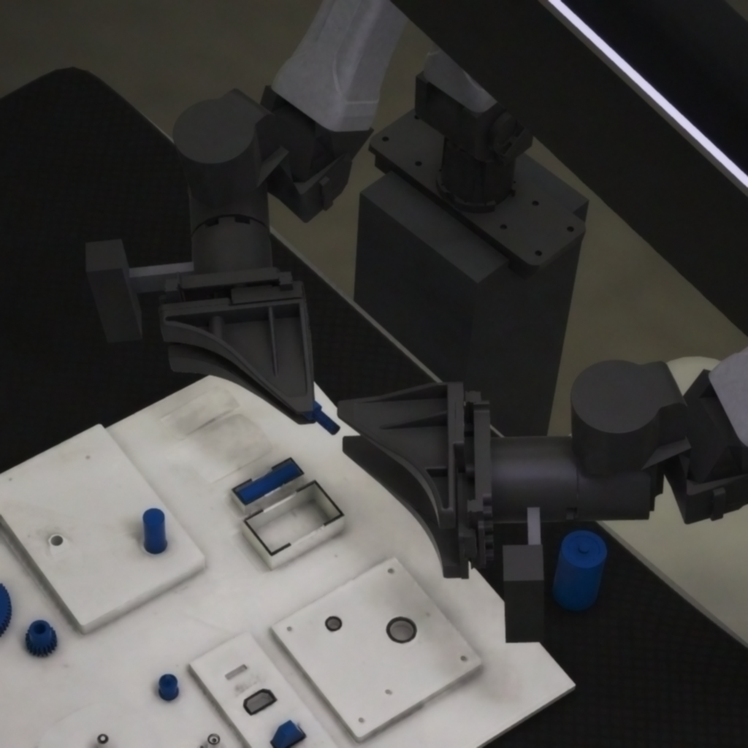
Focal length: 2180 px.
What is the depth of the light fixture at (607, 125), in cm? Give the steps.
Real size ~ 4.2 cm
Opposite edges: (568, 168), (638, 94)
Size in pixels = sqrt((638 - 568)**2 + (168 - 94)**2) = 102 px
Depth = focal length * real size / size in pixels = 2180 * 4.2 / 102 = 89.8 cm
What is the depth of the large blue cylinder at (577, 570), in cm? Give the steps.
Real size ~ 3.3 cm
Opposite edges: (557, 566), (601, 575)
Size in pixels = sqrt((601 - 557)**2 + (575 - 566)**2) = 45 px
Depth = focal length * real size / size in pixels = 2180 * 3.3 / 45 = 159.9 cm
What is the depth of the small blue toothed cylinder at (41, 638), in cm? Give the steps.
Real size ~ 2.5 cm
Opposite edges: (41, 620), (41, 654)
Size in pixels = 654 - 620 = 34 px
Depth = focal length * real size / size in pixels = 2180 * 2.5 / 34 = 160.3 cm
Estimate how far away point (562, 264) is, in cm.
191.7
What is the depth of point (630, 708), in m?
1.565
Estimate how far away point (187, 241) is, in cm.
182.4
